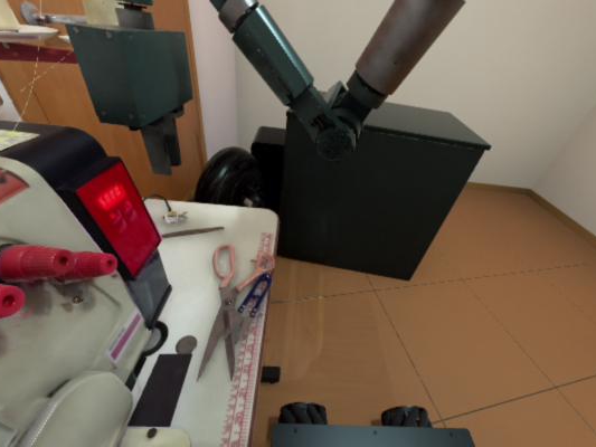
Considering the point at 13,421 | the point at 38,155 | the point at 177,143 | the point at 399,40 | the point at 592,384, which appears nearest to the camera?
the point at 13,421

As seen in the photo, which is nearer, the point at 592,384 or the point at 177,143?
the point at 177,143

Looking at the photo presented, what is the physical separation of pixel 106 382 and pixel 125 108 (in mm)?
261

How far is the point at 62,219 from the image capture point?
0.22m

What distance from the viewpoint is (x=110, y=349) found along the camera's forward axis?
0.27 metres

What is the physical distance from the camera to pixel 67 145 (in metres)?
0.23

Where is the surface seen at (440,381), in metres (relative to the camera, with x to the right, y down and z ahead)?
(0.602, 0.666, 1.053)

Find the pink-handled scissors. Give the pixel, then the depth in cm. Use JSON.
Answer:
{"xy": [227, 297], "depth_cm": 39.1}

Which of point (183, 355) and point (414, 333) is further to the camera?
point (414, 333)

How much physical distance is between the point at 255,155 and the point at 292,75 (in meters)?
1.17

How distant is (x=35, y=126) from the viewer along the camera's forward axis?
0.24 metres

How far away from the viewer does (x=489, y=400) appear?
101.2 cm

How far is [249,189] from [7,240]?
3.440ft

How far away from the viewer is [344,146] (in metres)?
0.37

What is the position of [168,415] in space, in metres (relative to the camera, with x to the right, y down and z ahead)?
(-0.138, 0.206, 0.279)

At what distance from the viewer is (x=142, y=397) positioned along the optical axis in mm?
289

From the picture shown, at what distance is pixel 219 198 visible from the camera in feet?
3.54

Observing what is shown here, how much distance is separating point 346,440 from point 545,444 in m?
0.86
